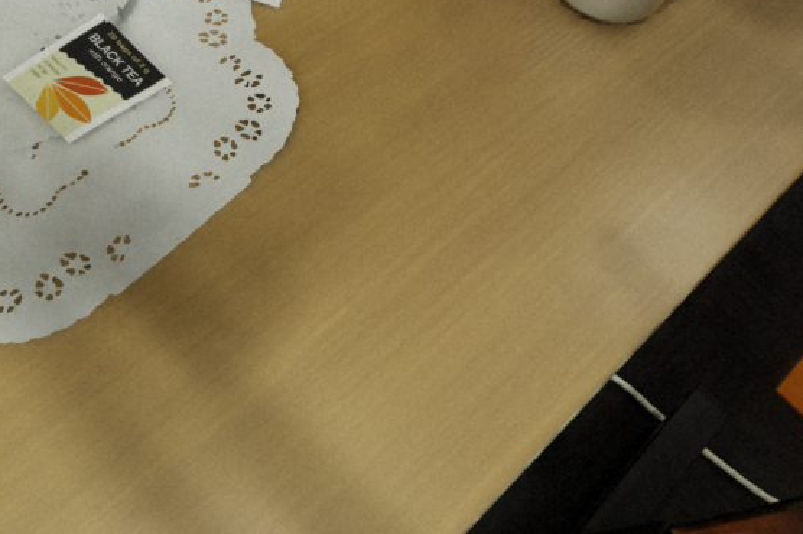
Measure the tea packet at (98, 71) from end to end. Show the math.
Physical span ~ 5.9 cm
Edges: (37, 111), (135, 48)
Span in pixels = sqrt((135 - 37)**2 + (111 - 48)**2) = 117 px
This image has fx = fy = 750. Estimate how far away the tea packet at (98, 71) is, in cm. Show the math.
Depth = focal length * physical span / span in pixels = 750 * 5.9 / 117 = 37.8 cm
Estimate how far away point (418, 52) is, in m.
0.426
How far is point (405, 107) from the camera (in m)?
0.407
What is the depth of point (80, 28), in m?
0.392
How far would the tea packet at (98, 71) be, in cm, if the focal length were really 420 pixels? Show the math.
Depth = focal length * physical span / span in pixels = 420 * 5.9 / 117 = 21.2 cm
